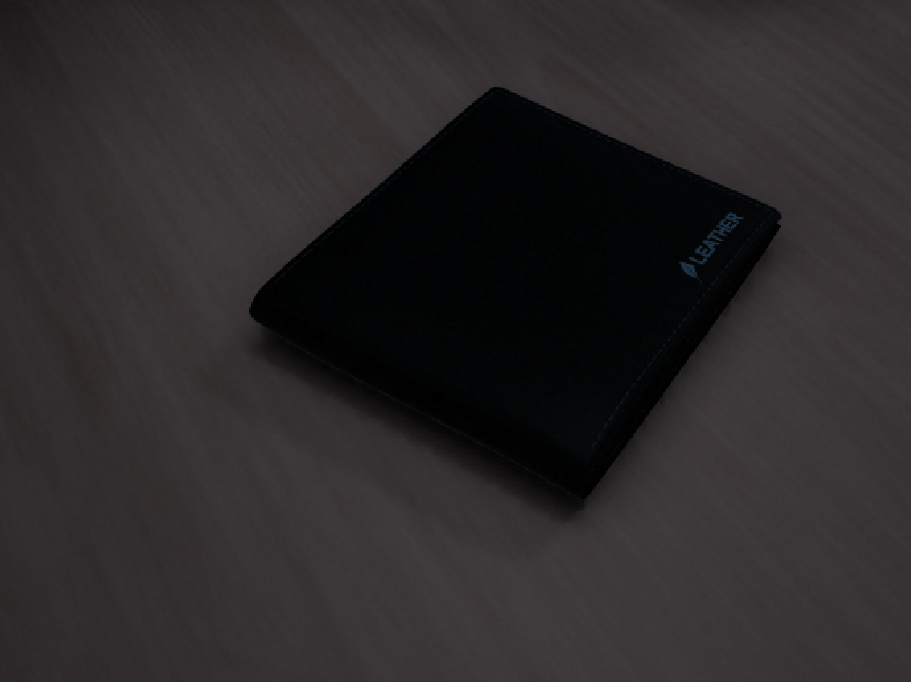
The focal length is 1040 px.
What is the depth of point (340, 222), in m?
0.281
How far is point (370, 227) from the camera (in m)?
0.278
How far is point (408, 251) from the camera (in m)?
0.273
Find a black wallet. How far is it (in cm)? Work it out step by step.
Pixel: (609, 258)
Opposite edges: (372, 190), (688, 359)
Span in pixels = √((688 − 372)² + (359 − 190)²) = 358 px
True span ≈ 9.9 cm
Depth = focal length × true span ÷ span in pixels = 1040 × 9.9 ÷ 358 = 28.8 cm
